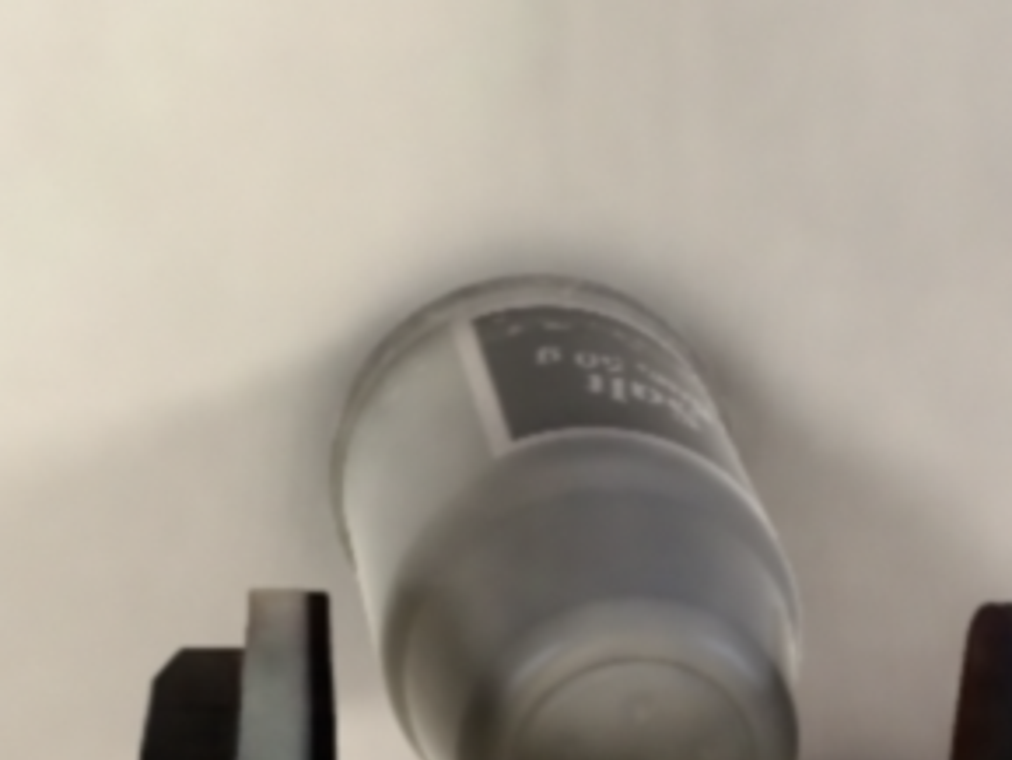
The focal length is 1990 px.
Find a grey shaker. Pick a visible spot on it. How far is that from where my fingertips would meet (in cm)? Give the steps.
Where the fingertips would meet: pixel (630, 686), depth ≈ 16.6 cm
Grey shaker: pixel (593, 618), depth ≈ 15.7 cm
Forward = object depth − fingertip depth = 15.7 − 16.6 = -0.9 cm
Right of the fingertips ≈ -0.5 cm
Down from the fingertips ≈ -0.7 cm
Straight-line distance = √(forward² + right² + down²) = √((-0.9)² + (-0.5)² + (-0.7)²) = 1.2 cm
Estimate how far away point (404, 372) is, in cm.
21.2
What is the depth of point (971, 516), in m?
0.230
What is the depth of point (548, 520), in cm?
16.9
